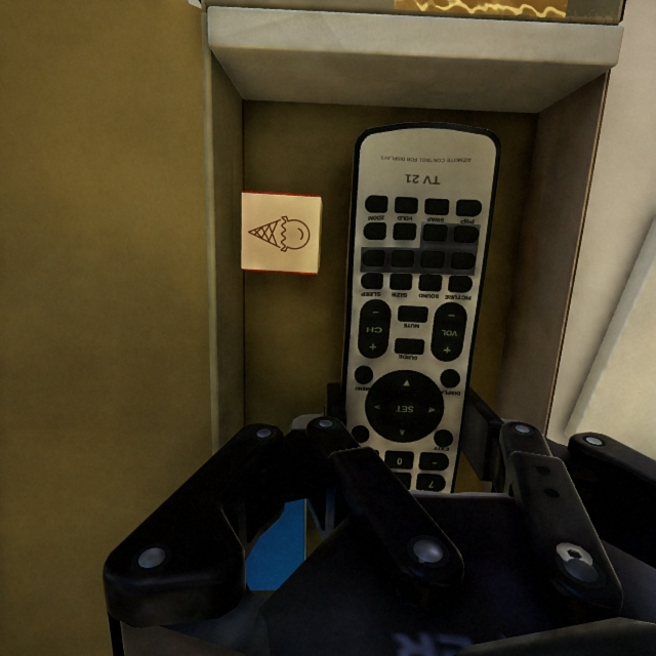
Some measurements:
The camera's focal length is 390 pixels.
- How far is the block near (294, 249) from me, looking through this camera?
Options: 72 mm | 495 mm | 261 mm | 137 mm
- 137 mm
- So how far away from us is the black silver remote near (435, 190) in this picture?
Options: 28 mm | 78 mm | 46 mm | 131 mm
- 131 mm
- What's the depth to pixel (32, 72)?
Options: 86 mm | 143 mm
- 86 mm
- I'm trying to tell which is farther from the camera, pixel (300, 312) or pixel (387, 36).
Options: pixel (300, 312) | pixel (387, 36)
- pixel (300, 312)
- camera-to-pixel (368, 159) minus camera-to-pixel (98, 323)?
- 24 mm
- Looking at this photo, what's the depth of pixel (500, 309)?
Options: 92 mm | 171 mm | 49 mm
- 171 mm
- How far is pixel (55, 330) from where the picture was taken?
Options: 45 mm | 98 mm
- 98 mm
